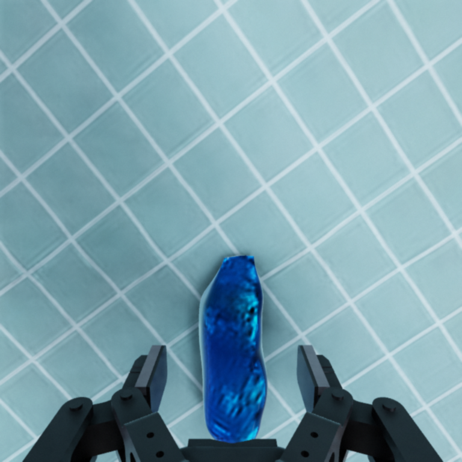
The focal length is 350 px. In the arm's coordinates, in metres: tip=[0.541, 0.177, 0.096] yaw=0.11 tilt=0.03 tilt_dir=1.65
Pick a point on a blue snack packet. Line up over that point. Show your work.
Blue snack packet: pixel (234, 305)
Spot straight below the gripper: (231, 354)
Offset right in the picture ≈ 0.001 m
Offset up in the picture ≈ 0.026 m
Picture right, in the arm's axes = (cos(yaw), sin(yaw)) = (cos(0.11), sin(0.11)) = (0.994, 0.110)
Picture up, in the arm's axes = (-sin(yaw), cos(yaw)) = (-0.110, 0.994)
Move = offset right × picture right + offset up × picture up = 0.001 × (0.994, 0.110) + 0.026 × (-0.110, 0.994) = (-0.002, 0.026) m
Goal = tip + move = (0.541, 0.177) + (-0.002, 0.026) = (0.539, 0.203) m
Distance to move = √((-0.002)² + 0.026²) = 0.026 m
Lined up to begin with (within 0.02 m)? 0.026 ≥ 0.02, so no
